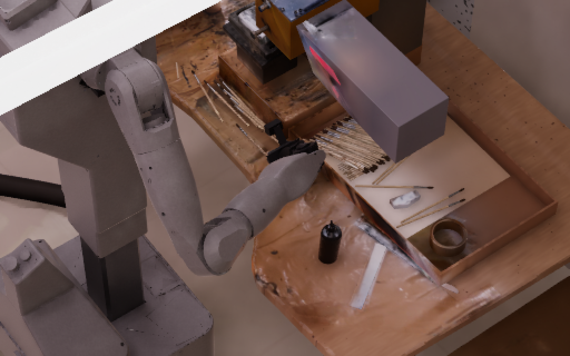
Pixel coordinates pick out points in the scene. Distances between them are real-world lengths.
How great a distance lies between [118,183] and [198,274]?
0.443 m

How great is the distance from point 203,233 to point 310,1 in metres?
0.645

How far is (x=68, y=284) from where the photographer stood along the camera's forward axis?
451.5cm

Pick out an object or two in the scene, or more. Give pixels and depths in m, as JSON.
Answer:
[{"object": "paper", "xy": [460, 155], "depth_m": 4.454}, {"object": "ruler", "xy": [372, 267], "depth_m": 4.233}, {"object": "brown tape roll", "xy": [448, 225], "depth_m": 4.294}, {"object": "long grey box", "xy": [351, 37], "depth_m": 4.071}, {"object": "small white stained block", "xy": [413, 197], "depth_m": 4.344}, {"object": "wooden tray", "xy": [510, 217], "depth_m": 4.332}]

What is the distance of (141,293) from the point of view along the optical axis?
15.578 ft

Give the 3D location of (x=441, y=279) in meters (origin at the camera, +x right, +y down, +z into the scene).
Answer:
(0.387, 0.252, 4.179)

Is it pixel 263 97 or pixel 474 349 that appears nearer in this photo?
pixel 474 349

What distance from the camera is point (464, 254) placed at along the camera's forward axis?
13.975 feet

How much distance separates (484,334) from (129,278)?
3.405ft

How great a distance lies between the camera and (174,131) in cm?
381.7

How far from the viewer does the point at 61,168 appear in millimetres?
4345

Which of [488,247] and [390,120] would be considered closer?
[390,120]

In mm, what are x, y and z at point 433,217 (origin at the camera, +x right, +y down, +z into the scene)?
(381, 101, 4327)

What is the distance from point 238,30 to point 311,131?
332mm

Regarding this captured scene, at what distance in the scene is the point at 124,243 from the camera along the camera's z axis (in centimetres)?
447.7

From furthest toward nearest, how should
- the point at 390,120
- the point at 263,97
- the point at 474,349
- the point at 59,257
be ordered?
the point at 59,257, the point at 263,97, the point at 474,349, the point at 390,120

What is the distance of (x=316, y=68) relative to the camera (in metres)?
4.111

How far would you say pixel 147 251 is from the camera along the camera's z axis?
16.082ft
